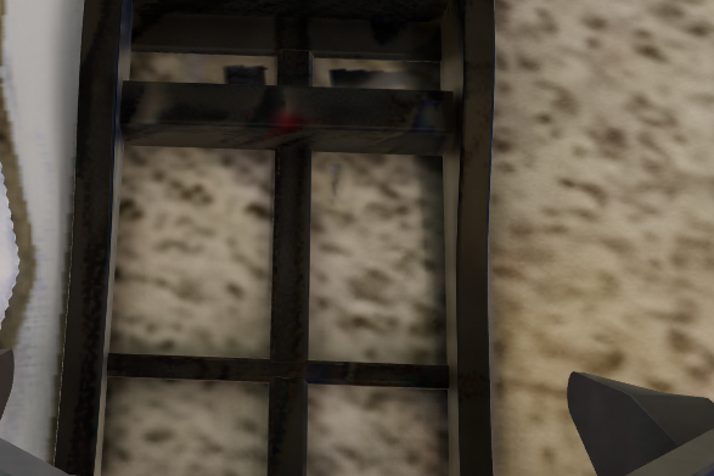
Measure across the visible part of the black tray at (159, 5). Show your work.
True size ~ 8.6 cm
Opposite edges: (74, 198), (488, 215)
Apparent size = sqrt((488 - 74)**2 + (215 - 198)**2) = 414 px
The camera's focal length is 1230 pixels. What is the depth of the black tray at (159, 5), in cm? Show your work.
Depth = focal length * true size / apparent size = 1230 * 8.6 / 414 = 25.6 cm
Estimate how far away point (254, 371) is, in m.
0.26
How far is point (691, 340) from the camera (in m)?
0.26
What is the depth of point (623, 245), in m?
0.27
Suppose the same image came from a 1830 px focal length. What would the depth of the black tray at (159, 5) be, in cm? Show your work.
Depth = focal length * true size / apparent size = 1830 * 8.6 / 414 = 38.0 cm
